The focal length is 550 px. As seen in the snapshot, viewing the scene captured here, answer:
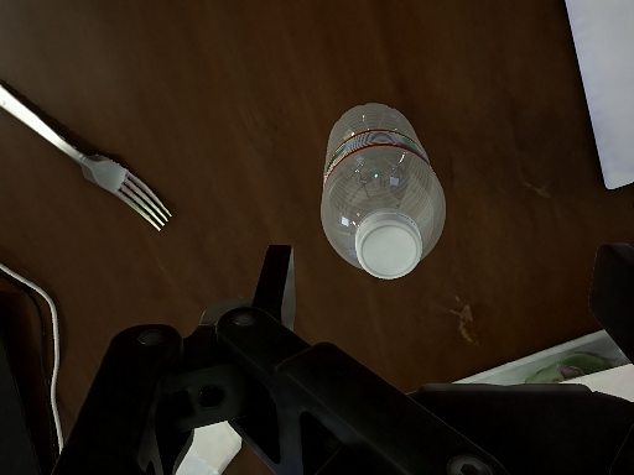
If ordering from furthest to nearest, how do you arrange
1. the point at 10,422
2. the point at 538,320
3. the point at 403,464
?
the point at 10,422, the point at 538,320, the point at 403,464

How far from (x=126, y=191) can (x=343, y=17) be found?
21.2 centimetres

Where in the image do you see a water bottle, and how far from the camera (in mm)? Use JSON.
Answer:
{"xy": [389, 165], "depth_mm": 254}

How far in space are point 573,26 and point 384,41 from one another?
0.413 feet

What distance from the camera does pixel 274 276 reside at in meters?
0.14

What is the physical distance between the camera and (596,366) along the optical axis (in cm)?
44.5

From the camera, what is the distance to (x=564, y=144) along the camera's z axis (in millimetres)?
405

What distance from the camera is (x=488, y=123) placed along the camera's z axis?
40.2cm

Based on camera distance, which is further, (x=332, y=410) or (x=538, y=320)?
(x=538, y=320)

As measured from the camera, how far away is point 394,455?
7.5 cm

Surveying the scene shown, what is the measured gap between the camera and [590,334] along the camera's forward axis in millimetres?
459

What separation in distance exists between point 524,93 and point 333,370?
14.00 inches

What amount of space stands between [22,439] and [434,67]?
0.49 meters

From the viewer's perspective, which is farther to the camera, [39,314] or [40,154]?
[39,314]

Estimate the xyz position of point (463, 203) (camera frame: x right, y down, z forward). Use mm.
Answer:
(114, -27, 427)

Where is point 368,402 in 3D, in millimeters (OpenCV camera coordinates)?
(8, 26, 86)

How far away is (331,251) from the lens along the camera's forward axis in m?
0.45

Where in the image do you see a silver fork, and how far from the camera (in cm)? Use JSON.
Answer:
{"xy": [108, 173], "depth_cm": 42.6}

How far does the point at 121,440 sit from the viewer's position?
0.08m
